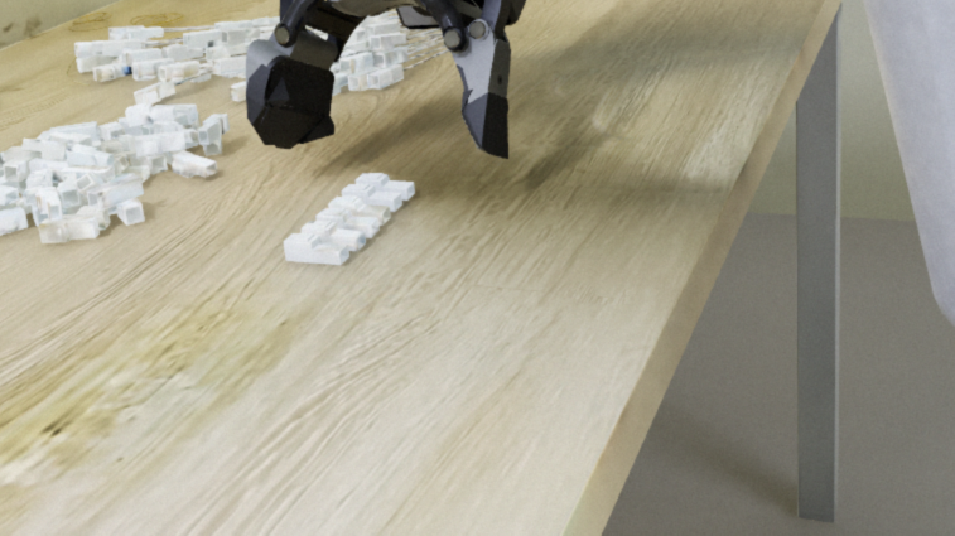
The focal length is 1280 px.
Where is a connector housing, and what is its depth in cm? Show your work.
Position in the image: (70, 225)
Opposite edges: (39, 231), (98, 228)
Size in the image = sqrt((98 - 39)**2 + (231 - 228)**2) = 59 px
Real size ~ 2.7 cm
Distance = focal length * real size / size in the image = 1280 * 2.7 / 59 = 58.6 cm
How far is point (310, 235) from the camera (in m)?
0.53
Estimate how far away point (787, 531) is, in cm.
147.0
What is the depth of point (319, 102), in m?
0.63
